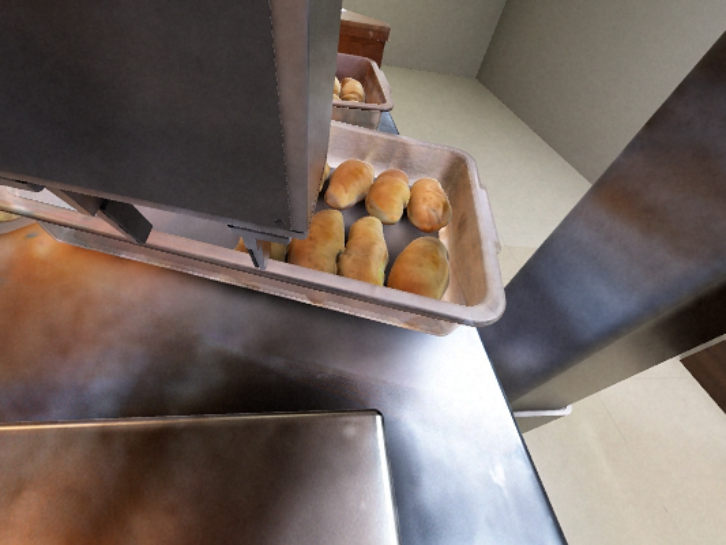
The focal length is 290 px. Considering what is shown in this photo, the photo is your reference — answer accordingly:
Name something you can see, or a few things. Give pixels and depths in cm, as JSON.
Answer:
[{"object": "golden bread roll", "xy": [349, 181], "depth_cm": 42.8}]

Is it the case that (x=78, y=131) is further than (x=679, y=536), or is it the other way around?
(x=679, y=536)

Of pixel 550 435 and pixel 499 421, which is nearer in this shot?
pixel 499 421

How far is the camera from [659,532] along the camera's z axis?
3.540ft

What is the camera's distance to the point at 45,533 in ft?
0.495

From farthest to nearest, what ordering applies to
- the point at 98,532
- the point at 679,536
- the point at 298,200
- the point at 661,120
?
the point at 679,536
the point at 661,120
the point at 98,532
the point at 298,200

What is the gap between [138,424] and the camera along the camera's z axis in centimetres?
19.2

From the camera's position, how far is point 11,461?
167 millimetres

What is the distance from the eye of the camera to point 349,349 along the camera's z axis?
0.300 m

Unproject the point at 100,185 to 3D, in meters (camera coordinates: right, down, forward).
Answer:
(-0.094, -0.031, 0.098)

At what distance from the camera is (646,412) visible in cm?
138.2

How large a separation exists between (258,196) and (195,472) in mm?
191

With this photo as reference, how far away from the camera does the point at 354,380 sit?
11.02 inches

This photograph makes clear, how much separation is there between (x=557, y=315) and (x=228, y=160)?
39.9cm

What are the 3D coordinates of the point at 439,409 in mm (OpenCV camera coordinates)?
(69, 127, 278)

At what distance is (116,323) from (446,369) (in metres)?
0.330

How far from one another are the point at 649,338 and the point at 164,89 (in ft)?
1.408

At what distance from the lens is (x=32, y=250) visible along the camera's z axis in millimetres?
306
